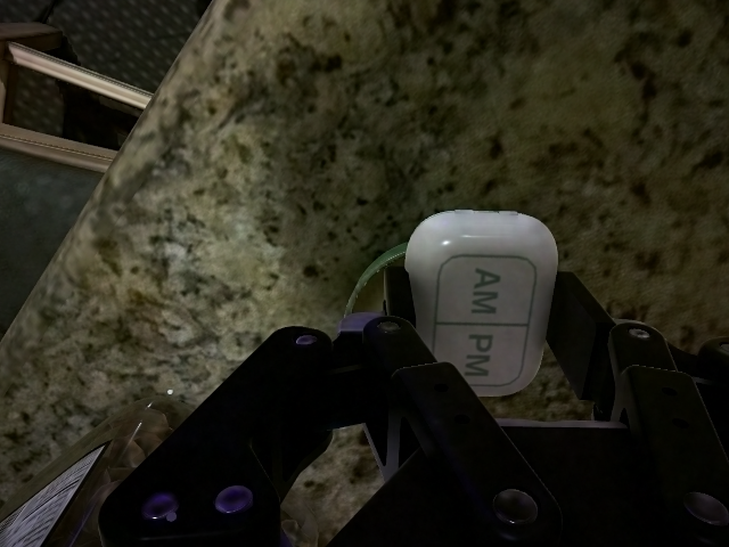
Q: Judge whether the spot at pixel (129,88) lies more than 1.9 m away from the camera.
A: No
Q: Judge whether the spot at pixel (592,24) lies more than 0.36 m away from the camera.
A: No
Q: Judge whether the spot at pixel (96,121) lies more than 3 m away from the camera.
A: No
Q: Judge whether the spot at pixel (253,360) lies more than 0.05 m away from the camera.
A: Yes
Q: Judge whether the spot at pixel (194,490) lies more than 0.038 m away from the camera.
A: Yes
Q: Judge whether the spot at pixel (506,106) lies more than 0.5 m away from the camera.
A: No
